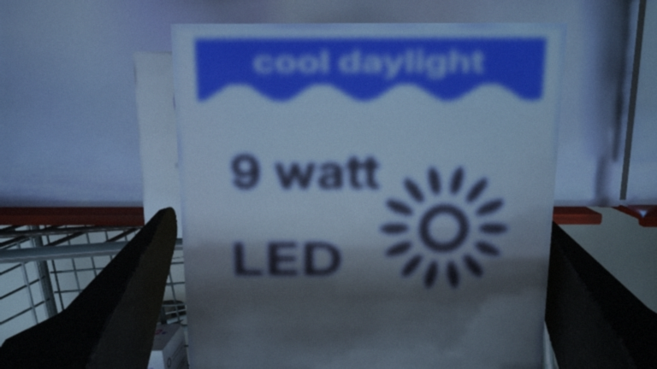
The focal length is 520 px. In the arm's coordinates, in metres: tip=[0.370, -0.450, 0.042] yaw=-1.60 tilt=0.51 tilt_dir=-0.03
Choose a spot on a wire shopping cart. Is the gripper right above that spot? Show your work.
Wire shopping cart: pixel (92, 249)
Where the gripper would land: (341, 157)
Error right in the picture ≈ -0.127 m
Error up in the picture ≈ -0.059 m
Picture right, in the arm's axes = (cos(yaw), sin(yaw)) = (cos(-1.60), sin(-1.60)) = (-0.029, -1.000)
Picture up, in the arm's axes = (-sin(yaw), cos(yaw)) = (1.000, -0.029)
Move = error right * picture right + error up * picture up = -0.127 * (-0.029, -1.000) + (-0.059) * (1.000, -0.029) = (-0.055, 0.129) m
New position = tip + move = (0.370, -0.450) + (-0.055, 0.129) = (0.315, -0.321) m
Distance to move = sqrt((-0.055)^2 + 0.129^2) = 0.140 m
Lined up (within 0.02 m)? 0.140 >= 0.02, so no
